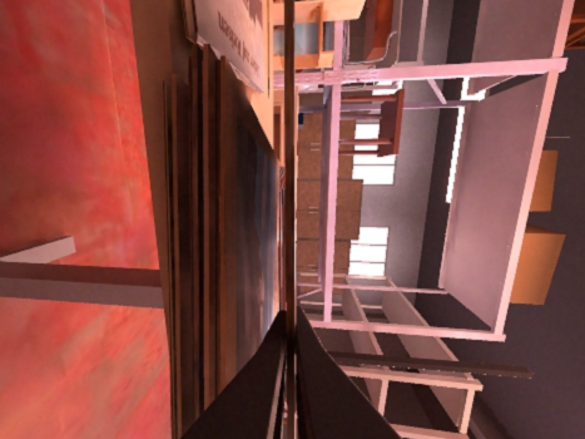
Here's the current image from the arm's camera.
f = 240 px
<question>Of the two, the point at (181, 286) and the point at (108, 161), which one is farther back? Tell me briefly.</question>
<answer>Farther: the point at (108, 161)</answer>
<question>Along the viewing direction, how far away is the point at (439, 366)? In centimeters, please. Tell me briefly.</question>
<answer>Maybe 160.3 cm.</answer>
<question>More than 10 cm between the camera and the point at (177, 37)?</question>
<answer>Yes.</answer>
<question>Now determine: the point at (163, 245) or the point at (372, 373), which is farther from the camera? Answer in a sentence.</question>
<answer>The point at (372, 373), it's more distant.</answer>
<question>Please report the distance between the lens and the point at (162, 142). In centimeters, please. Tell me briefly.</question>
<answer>15.6 cm or so.</answer>
